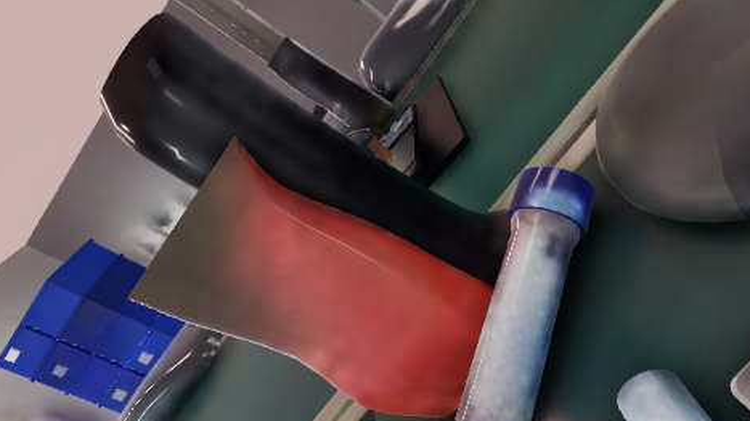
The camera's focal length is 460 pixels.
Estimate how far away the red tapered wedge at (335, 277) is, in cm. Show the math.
Actual size ≈ 7.1 cm
Edge pixels: (290, 356), (368, 221)
Size in the image = sqrt((368 - 290)^2 + (356 - 221)^2) = 156 px
Distance = focal length * actual size / size in the image = 460 * 7.1 / 156 = 20.9 cm
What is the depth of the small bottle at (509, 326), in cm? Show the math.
Actual size ≈ 2.6 cm
Edge pixels: (485, 320), (550, 337)
Size in the image = sqrt((550 - 485)^2 + (337 - 320)^2) = 67 px
Distance = focal length * actual size / size in the image = 460 * 2.6 / 67 = 17.9 cm
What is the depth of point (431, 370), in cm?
20.7
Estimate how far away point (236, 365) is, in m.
0.595
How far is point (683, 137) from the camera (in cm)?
16.0
